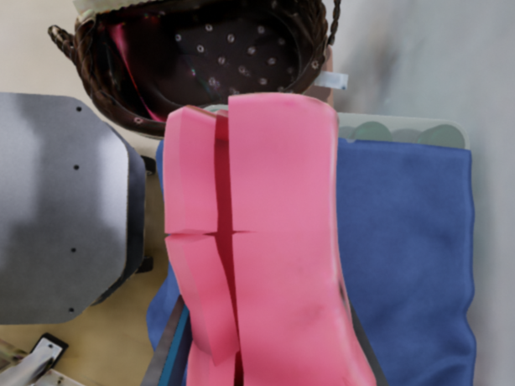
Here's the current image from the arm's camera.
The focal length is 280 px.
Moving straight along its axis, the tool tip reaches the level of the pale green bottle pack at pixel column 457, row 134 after 14 centimetres.
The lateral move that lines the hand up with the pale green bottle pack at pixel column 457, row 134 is 16 centimetres to the right.
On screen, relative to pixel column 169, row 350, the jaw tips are higher.
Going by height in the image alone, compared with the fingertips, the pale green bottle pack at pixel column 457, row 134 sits higher.
